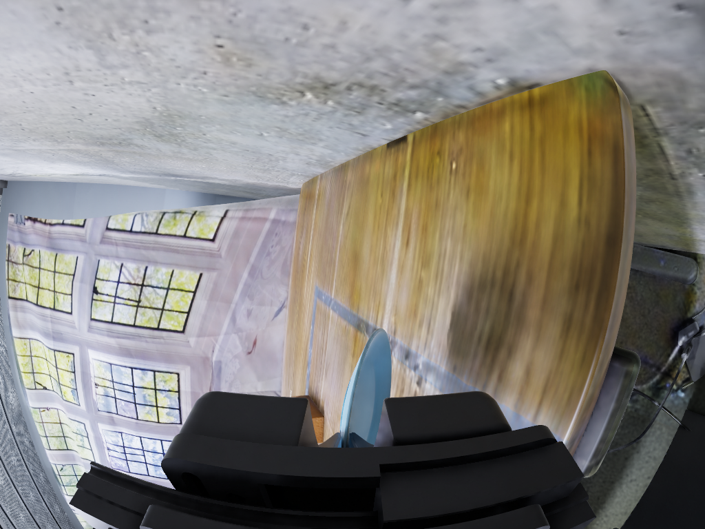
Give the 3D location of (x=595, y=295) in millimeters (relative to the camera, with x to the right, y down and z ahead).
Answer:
(123, 15, 123)

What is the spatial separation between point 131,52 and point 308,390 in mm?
587

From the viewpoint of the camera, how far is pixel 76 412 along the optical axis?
23.46 inches

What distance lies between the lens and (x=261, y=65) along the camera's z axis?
186 mm

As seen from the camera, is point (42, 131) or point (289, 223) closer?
point (42, 131)

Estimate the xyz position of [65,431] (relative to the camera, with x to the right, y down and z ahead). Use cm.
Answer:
(-94.9, 55.3, 60.3)

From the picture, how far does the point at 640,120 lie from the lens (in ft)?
0.44

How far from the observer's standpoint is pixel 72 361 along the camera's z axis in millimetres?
596

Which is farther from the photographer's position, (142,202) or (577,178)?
(142,202)

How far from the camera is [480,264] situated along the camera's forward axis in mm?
205

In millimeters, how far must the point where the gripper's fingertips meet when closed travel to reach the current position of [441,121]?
259

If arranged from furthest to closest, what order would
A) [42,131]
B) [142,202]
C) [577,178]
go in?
[142,202], [42,131], [577,178]

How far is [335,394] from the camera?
438mm

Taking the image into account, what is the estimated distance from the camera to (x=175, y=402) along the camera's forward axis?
0.70m

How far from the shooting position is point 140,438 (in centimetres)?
66.5

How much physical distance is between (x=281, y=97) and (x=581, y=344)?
290 millimetres

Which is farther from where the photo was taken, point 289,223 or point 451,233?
point 289,223

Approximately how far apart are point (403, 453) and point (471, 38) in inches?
7.13

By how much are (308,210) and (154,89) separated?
46.3cm

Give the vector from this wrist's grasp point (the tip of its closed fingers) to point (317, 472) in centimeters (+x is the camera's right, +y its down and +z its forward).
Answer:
(0.0, -6.3, -10.9)

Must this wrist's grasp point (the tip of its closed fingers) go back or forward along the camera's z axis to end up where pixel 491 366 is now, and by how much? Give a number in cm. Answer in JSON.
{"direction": "forward", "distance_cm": 4.3}

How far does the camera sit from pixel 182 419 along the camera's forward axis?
2.327 feet

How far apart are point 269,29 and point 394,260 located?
0.24m

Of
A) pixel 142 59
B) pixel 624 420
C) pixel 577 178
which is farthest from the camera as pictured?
pixel 624 420

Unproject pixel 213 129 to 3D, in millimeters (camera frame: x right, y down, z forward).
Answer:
(-180, -175, 349)

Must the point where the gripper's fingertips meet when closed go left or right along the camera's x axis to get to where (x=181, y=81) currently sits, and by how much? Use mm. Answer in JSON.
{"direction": "left", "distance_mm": 144}

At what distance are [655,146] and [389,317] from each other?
30.6 cm
